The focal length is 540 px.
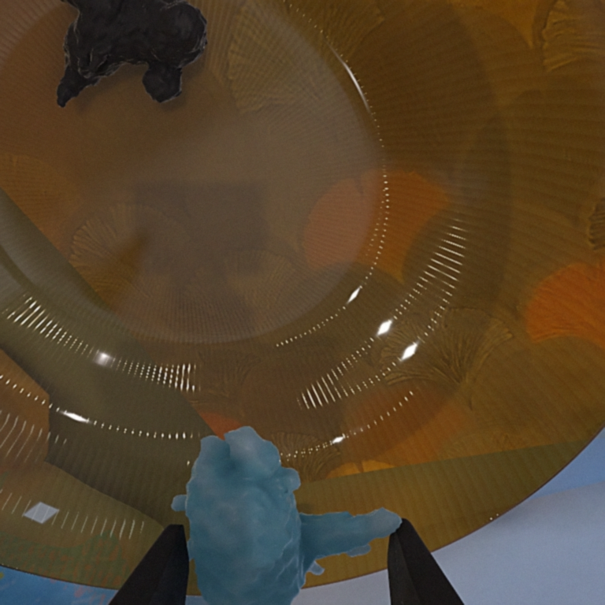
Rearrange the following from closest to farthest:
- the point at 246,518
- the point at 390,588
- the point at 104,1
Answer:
the point at 246,518, the point at 390,588, the point at 104,1

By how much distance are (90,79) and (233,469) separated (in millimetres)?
128

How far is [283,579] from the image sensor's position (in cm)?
10.1

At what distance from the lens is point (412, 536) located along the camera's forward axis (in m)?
0.100

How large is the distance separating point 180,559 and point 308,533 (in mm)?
26

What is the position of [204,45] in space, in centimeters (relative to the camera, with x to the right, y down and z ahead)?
(-2.8, -7.2, 15.1)

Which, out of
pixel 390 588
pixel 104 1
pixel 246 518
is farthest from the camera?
pixel 104 1

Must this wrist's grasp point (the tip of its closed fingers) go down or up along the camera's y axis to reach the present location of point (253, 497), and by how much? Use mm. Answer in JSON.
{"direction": "up", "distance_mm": 18}

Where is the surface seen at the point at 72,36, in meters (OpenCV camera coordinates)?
(-0.065, -0.075, 0.151)

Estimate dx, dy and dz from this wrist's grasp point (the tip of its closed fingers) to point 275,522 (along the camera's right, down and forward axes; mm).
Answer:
(-1, -12, -20)

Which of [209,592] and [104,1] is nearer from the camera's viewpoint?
[209,592]

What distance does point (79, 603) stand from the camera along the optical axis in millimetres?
260

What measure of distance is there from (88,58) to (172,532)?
12.8cm

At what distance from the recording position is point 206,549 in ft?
0.305

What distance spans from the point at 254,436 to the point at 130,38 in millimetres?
116

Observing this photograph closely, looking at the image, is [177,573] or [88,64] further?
[88,64]

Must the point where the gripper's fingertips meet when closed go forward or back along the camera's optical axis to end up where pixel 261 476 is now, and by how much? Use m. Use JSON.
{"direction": "back", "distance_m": 0.023}

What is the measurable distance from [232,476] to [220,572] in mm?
20

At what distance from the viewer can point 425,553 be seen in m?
0.095

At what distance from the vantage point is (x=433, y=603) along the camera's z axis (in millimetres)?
83

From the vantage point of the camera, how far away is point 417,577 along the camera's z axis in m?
0.089

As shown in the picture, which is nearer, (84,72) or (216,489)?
(216,489)

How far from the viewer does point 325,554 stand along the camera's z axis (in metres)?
0.108

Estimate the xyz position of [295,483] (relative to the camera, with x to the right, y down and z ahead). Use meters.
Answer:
(-0.001, 0.031, 0.092)

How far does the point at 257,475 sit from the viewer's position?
0.294 ft

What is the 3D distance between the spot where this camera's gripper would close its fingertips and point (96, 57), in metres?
0.134
